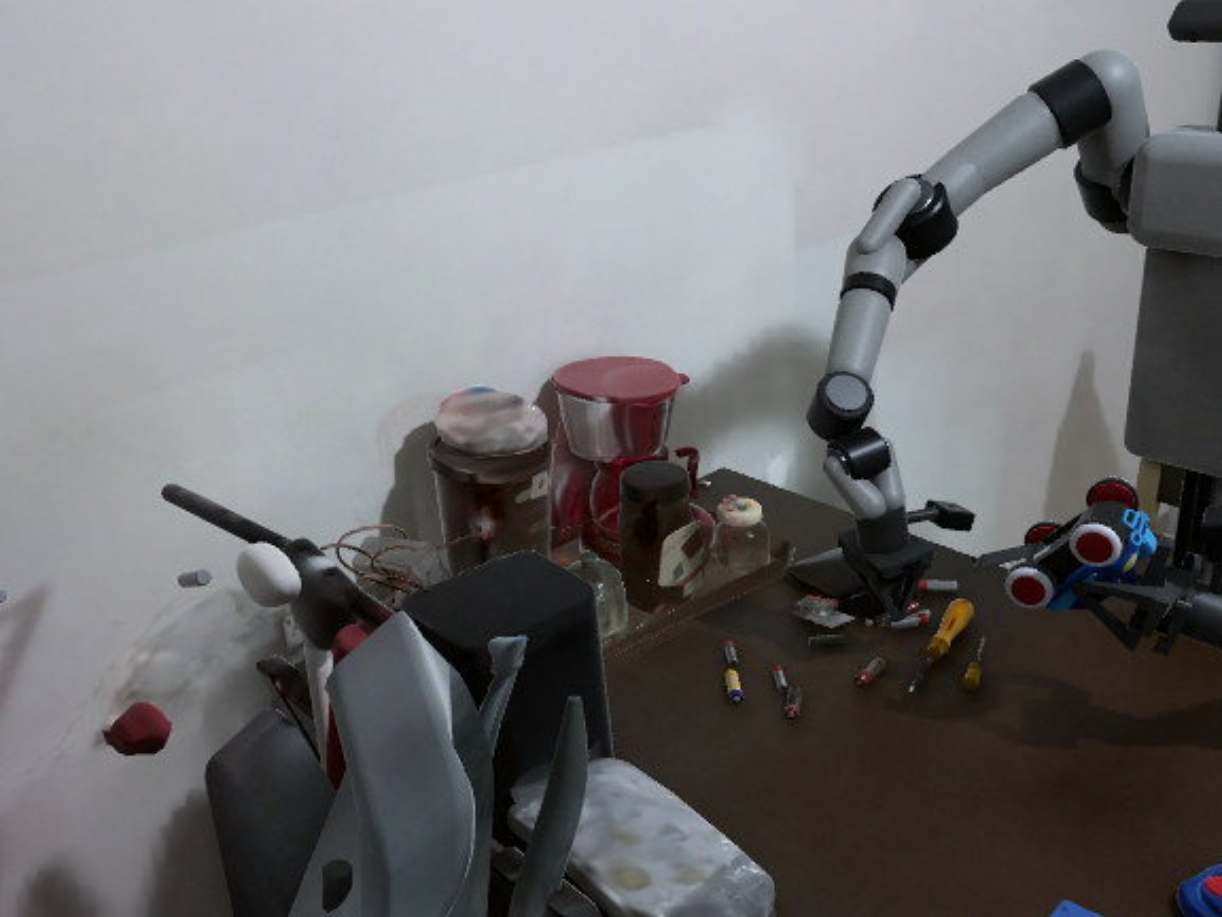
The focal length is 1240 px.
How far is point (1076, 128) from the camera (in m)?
1.457
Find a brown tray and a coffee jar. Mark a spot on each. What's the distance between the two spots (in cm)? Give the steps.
Brown tray: pixel (643, 623), depth: about 151.5 cm
Coffee jar: pixel (665, 580), depth: about 155.4 cm
Gap in the image plane: about 5.6 cm
Depth gap = 155.4 - 151.5 = 3.9 cm
Distance = sqrt(gap in the image plane^2 + depth gap^2) = sqrt(5.6^2 + 3.9^2) = 6.8 cm
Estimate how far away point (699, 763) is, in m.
1.310
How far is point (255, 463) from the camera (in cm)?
147.4
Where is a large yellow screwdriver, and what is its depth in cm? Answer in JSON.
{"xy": [955, 616], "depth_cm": 148.7}
